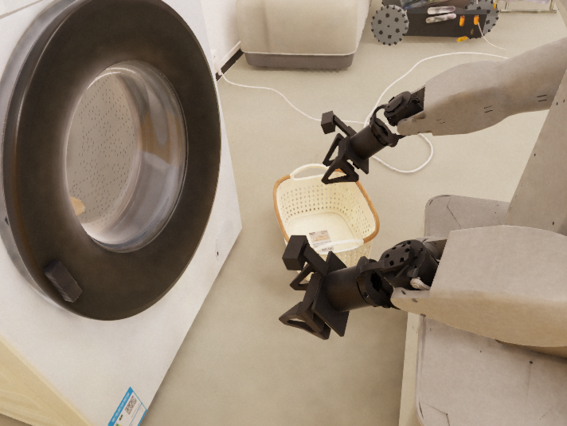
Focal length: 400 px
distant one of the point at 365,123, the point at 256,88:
point at 256,88
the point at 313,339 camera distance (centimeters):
89.3
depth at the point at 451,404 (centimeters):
53.8
